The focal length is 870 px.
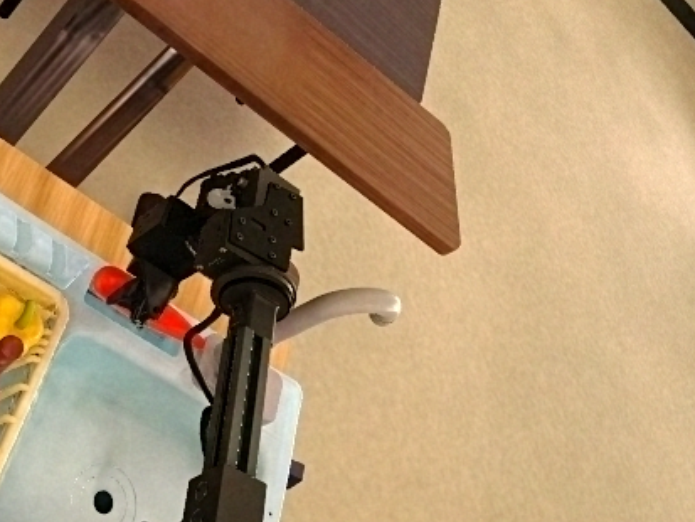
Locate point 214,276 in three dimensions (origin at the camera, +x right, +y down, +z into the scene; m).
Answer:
(-0.078, 0.009, 0.509)

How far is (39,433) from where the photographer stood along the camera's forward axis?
65.9 cm

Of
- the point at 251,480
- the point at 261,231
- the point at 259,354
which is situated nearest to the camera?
the point at 251,480

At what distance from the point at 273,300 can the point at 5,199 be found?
0.274 m

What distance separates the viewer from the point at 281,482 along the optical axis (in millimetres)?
735

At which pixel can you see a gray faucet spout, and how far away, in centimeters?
[362, 300], 65.6 centimeters

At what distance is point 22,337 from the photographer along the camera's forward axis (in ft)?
1.938

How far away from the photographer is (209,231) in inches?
20.05

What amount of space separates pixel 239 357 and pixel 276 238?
0.289 feet

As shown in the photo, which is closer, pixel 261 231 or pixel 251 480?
pixel 251 480

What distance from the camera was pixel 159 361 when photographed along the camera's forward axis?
2.280ft

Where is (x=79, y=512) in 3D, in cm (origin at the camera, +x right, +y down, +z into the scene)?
(-20.5, 19.3, 65.9)

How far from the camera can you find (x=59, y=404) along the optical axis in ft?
2.238

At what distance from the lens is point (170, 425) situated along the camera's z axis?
2.431 feet

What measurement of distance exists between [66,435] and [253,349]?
27.2 cm

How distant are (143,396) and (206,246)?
259 mm

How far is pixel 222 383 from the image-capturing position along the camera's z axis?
1.524 ft

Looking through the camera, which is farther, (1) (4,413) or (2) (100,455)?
(2) (100,455)
